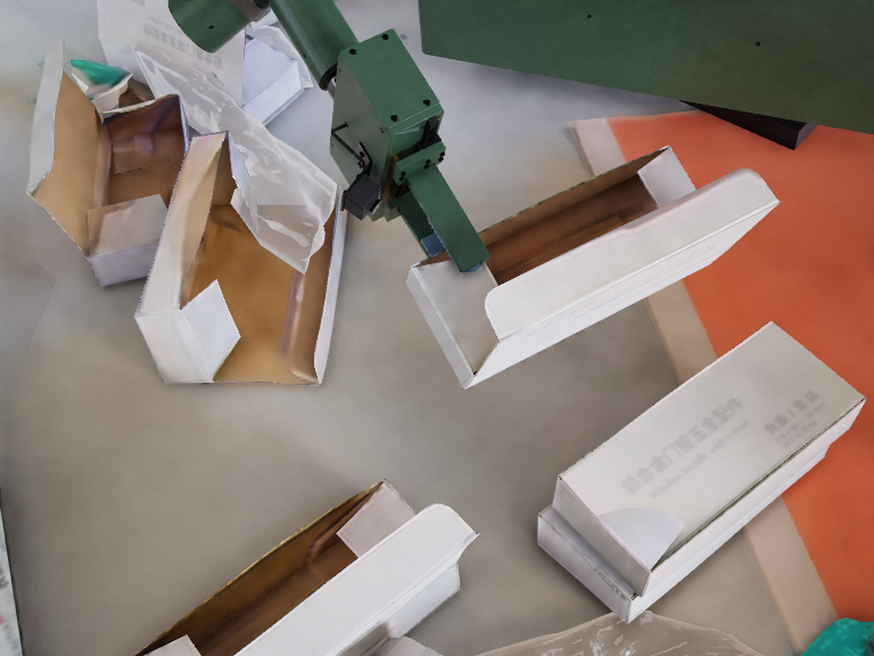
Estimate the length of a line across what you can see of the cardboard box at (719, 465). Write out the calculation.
True span ≈ 9.8 cm
Opposite edges: (665, 396), (753, 508)
Apparent span = √((753 - 665)² + (508 - 396)²) = 142 px
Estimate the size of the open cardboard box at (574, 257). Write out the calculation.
True span ≈ 23.9 cm
Opposite edges: (432, 330), (750, 168)
Apparent span = √((750 - 432)² + (330 - 168)²) = 357 px
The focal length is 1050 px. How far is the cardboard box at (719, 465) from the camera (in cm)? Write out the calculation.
Distance = focal length × true span / apparent span = 1050 × 9.8 / 142 = 72.5 cm
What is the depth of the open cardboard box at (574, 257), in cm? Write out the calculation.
Distance = focal length × true span / apparent span = 1050 × 23.9 / 357 = 70.3 cm
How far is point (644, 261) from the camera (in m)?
0.664
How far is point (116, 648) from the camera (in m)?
0.753
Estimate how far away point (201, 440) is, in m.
0.865
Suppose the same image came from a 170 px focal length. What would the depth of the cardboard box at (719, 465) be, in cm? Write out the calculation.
Distance = focal length × true span / apparent span = 170 × 9.8 / 142 = 11.7 cm
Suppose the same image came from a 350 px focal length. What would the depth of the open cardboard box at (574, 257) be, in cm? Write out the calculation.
Distance = focal length × true span / apparent span = 350 × 23.9 / 357 = 23.4 cm
